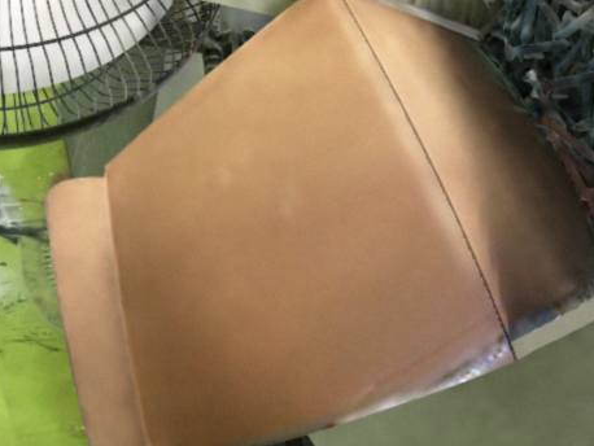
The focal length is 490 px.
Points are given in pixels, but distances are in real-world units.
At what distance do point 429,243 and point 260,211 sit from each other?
5.2cm

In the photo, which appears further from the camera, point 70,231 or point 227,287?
point 70,231

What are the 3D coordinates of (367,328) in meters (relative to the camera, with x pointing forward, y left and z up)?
(0.119, -0.018, -0.026)

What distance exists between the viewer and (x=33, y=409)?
0.68 m

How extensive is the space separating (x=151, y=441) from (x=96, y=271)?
68 mm

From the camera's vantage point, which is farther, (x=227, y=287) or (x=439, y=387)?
(x=227, y=287)

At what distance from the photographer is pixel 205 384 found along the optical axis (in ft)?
0.45

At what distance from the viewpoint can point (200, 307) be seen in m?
0.15

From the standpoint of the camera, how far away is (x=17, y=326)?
81.1 centimetres

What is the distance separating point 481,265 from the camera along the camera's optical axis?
109mm

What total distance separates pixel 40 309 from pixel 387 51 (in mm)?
934

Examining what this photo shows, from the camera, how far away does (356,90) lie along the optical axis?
134 millimetres

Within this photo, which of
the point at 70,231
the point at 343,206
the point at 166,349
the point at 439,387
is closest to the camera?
the point at 439,387

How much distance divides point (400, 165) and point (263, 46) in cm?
6.7

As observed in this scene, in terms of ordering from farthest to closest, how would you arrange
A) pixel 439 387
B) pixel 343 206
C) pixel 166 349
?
pixel 166 349 → pixel 343 206 → pixel 439 387

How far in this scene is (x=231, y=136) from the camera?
156mm

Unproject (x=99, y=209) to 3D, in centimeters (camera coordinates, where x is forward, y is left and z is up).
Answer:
(18.8, 8.1, 0.4)

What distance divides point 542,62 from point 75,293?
0.20 meters

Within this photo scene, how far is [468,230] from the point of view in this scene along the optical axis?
0.371ft

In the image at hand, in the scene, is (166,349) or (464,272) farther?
(166,349)

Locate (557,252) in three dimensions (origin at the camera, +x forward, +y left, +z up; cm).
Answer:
(13.1, -7.7, -1.0)

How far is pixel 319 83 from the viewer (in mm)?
141
